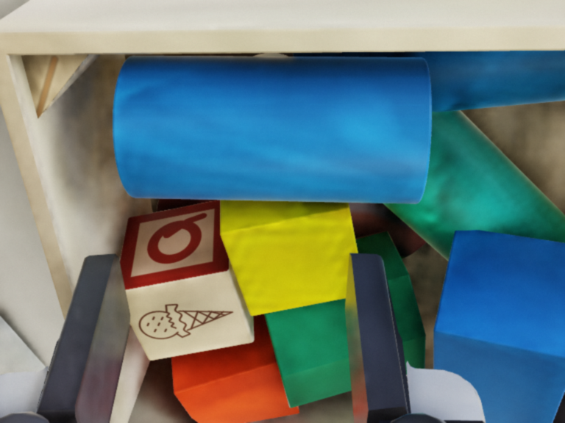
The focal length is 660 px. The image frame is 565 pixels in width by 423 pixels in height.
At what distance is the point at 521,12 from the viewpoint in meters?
0.108

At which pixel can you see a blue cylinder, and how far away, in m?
(323, 107), 0.120 m

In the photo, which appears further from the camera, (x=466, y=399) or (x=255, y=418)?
(x=255, y=418)

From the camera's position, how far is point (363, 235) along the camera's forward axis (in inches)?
7.21

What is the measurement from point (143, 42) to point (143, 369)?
113mm

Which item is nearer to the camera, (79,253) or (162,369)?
(79,253)

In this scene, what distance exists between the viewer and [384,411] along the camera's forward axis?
0.340 ft

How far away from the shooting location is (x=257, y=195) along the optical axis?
0.131m

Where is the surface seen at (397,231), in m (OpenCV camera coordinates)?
(0.032, 0.006, 0.181)

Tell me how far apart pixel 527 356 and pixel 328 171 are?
5.9 cm

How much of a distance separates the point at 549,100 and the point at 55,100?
105 millimetres

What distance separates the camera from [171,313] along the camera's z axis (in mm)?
161

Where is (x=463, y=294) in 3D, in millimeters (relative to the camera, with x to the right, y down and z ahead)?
(40, 19, 147)

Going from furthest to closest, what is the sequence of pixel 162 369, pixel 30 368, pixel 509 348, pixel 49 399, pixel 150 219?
pixel 30 368, pixel 162 369, pixel 150 219, pixel 509 348, pixel 49 399

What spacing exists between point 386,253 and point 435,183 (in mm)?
28

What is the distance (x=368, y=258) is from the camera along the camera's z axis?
129 millimetres

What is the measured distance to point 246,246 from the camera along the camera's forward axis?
5.80 inches

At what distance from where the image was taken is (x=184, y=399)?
0.180 meters
